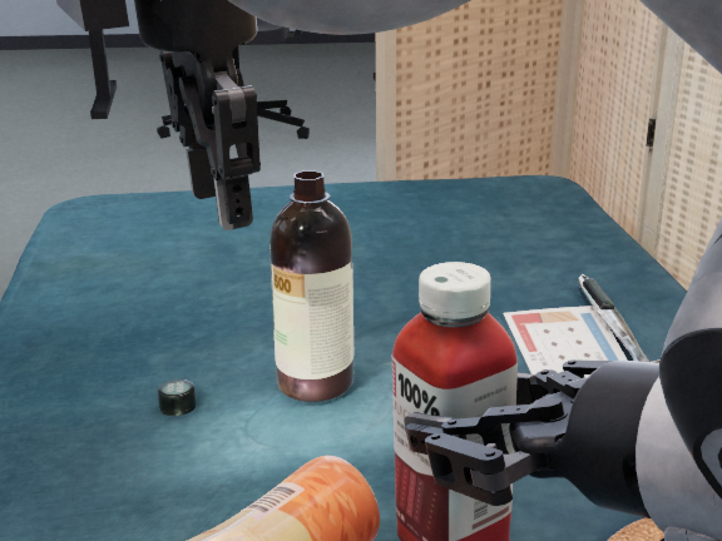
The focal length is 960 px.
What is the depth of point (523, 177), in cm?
138.2
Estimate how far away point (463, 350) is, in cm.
53.5
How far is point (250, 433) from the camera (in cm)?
76.4
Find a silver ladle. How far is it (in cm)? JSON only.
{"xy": [589, 283], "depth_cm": 100.8}
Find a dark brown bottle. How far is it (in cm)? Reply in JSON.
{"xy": [322, 259], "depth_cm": 75.5}
